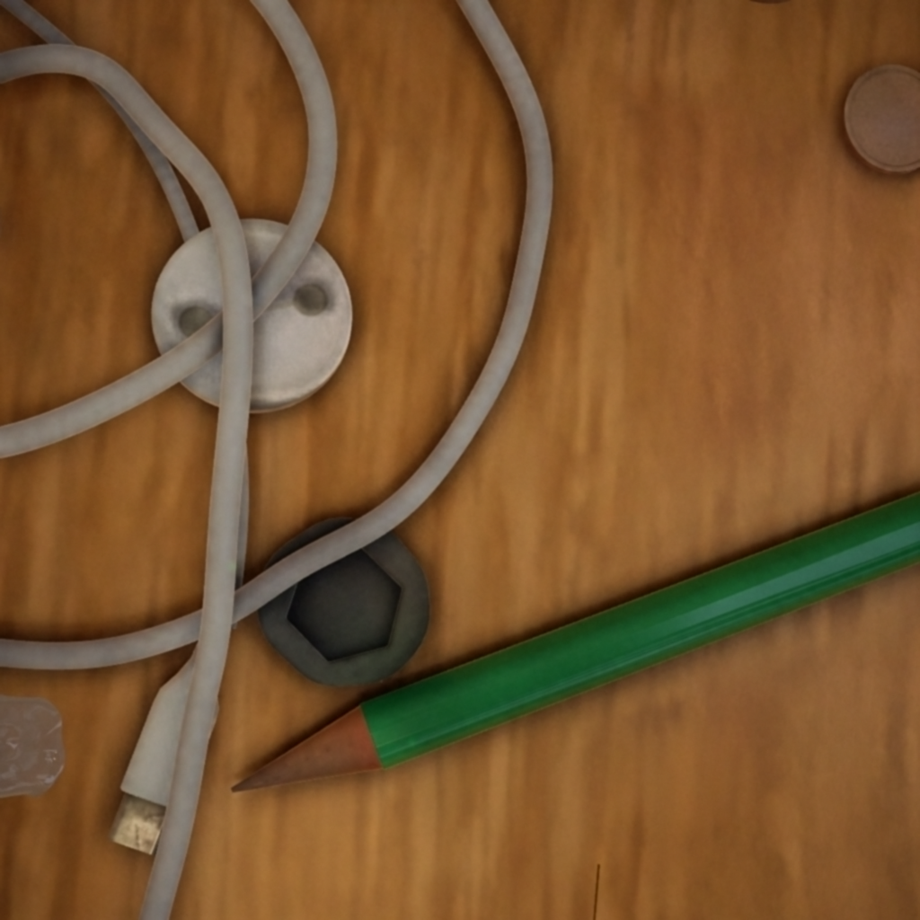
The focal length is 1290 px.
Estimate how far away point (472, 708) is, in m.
0.199
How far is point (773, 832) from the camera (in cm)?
21.3
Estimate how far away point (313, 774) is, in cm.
19.8
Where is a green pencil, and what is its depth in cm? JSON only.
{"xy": [528, 682], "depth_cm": 20.0}
